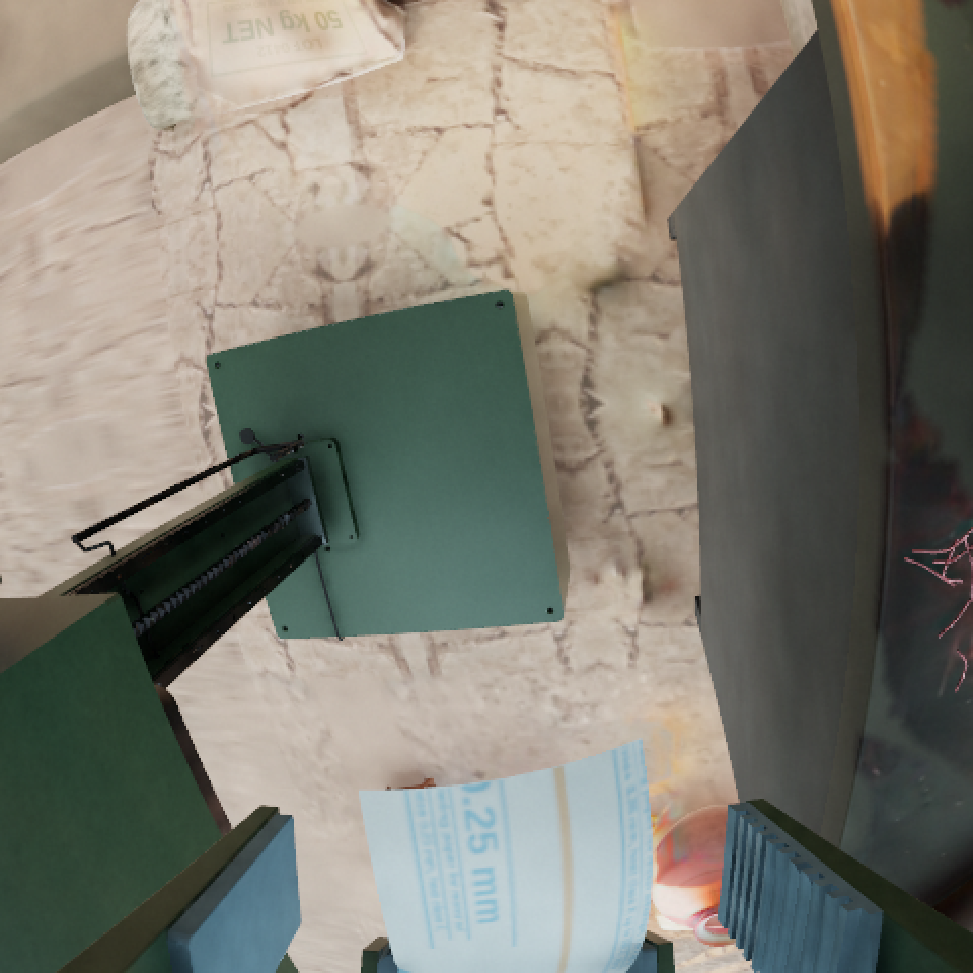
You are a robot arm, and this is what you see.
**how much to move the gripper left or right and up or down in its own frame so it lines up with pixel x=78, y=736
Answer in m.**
left 0.167 metres, down 0.016 metres

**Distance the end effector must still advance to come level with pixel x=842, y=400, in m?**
0.218 metres

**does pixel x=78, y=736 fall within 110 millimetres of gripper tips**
no

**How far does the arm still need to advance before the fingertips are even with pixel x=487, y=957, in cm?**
1.1 centimetres

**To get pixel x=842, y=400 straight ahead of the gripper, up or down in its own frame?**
up

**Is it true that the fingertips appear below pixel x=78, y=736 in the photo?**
yes

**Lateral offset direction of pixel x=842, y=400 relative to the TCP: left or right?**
right

